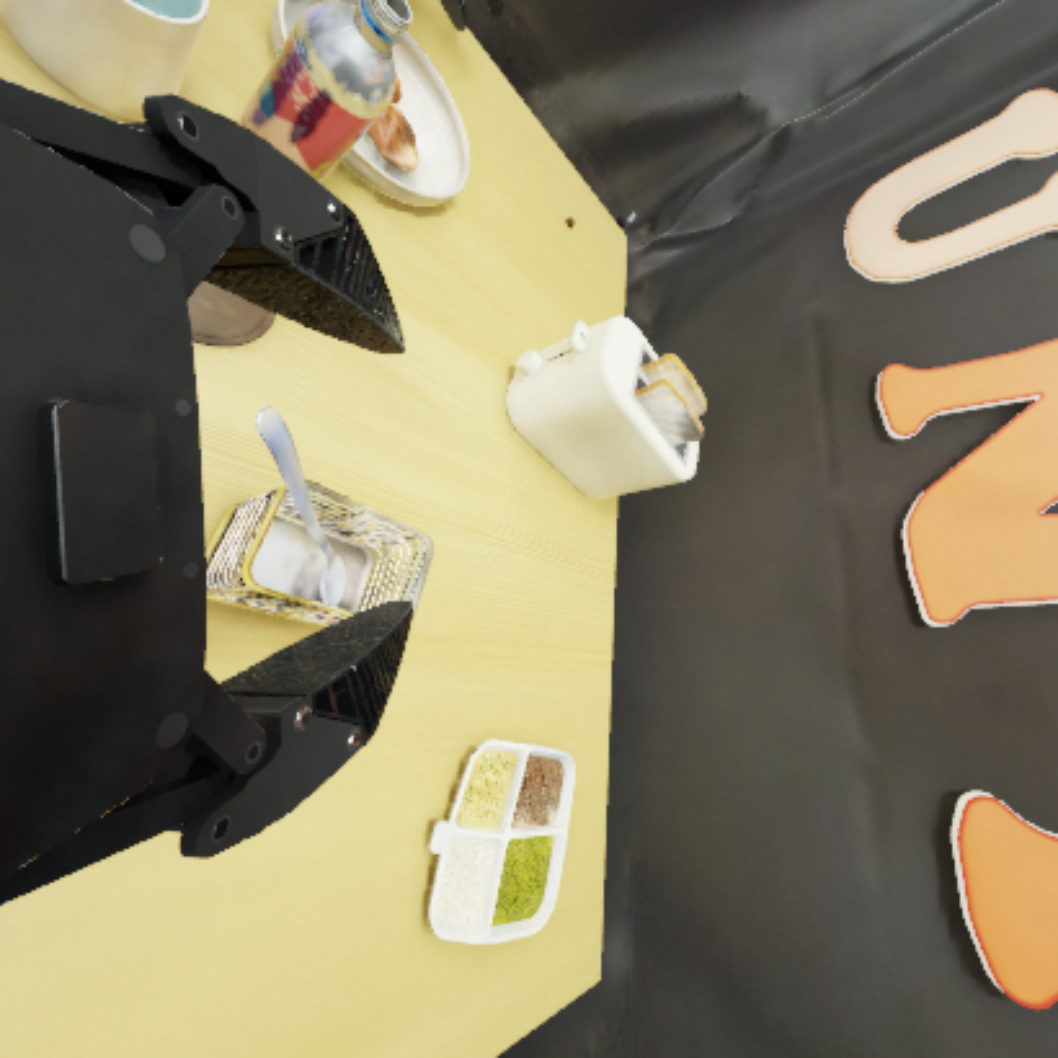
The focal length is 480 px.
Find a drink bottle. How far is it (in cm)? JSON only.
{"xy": [339, 58], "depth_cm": 32.4}
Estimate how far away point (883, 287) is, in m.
0.74
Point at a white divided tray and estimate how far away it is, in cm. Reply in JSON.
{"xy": [501, 894], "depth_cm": 46.6}
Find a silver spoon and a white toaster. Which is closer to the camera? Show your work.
Silver spoon: at (269, 434), depth ≈ 25.9 cm
White toaster: at (612, 447), depth ≈ 59.6 cm
Depths: 25.9 < 59.6
Closer: silver spoon
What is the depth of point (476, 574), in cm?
52.7
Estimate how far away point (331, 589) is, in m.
0.39
